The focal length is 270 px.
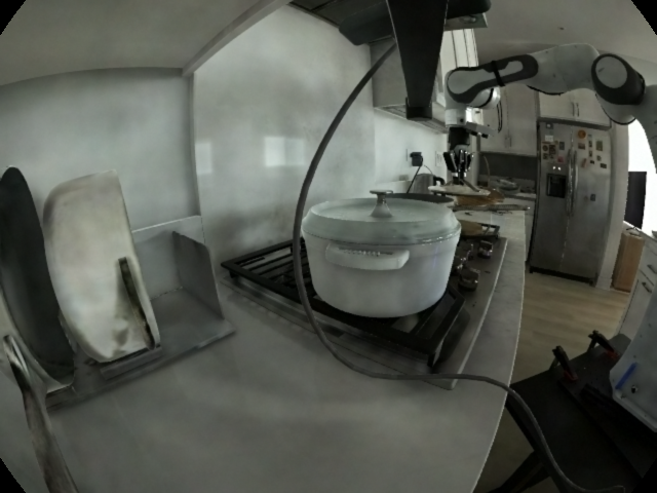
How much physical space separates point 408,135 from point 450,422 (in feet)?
4.648

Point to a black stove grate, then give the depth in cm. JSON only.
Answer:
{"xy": [414, 343], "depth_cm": 28.9}

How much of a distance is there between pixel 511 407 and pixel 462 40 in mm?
1720

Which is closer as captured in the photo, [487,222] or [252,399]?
[252,399]

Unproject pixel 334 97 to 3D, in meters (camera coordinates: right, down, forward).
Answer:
(0.019, -0.511, 0.824)

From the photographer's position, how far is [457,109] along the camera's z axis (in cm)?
64.4

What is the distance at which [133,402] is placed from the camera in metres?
0.232

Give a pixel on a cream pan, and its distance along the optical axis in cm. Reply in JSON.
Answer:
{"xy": [73, 250], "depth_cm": 18.3}

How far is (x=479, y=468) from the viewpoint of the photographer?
0.157 metres

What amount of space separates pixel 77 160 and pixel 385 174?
1169mm

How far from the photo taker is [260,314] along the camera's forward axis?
0.449 m

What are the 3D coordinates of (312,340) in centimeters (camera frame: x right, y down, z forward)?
(-2.3, 13.8, 37.8)

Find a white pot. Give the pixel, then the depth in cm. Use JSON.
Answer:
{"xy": [383, 277], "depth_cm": 30.9}

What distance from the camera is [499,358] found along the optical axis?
0.296 m

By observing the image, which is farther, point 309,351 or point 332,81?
point 332,81

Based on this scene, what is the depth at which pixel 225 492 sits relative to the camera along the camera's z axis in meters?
0.151

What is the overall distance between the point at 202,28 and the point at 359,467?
24.74 inches

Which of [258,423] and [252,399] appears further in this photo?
[252,399]

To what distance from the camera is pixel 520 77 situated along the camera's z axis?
40.5cm

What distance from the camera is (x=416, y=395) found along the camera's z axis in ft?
0.862
